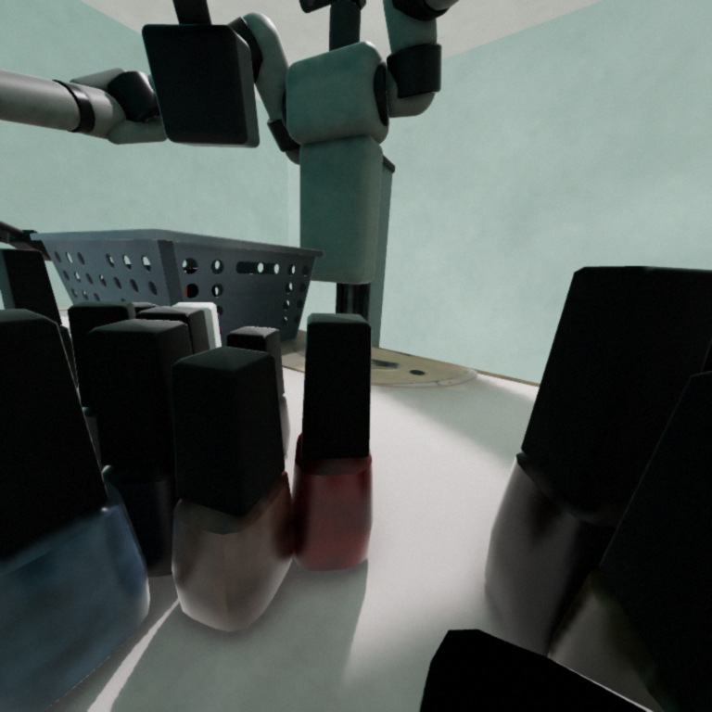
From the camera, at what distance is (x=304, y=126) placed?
58.6cm

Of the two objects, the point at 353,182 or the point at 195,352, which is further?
the point at 353,182

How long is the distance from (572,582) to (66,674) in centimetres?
10.5

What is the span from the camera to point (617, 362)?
5.3cm

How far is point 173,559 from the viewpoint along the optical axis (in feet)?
0.24

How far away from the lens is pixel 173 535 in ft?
0.24

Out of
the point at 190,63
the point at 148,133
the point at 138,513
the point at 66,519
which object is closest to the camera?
the point at 66,519

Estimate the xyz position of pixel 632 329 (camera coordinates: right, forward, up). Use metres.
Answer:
(0.048, 0.052, 0.005)

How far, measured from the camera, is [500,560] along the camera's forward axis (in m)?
0.08

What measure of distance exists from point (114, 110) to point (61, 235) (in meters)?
0.40

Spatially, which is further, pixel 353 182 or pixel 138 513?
pixel 353 182

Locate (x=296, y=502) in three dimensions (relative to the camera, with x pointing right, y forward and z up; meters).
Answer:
(-0.017, 0.085, -0.042)

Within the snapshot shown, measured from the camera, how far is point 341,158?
593mm

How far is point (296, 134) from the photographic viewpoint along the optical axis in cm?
60.5

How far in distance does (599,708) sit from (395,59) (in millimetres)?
721

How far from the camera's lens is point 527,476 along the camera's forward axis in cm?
7.2

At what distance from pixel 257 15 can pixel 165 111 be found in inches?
26.38
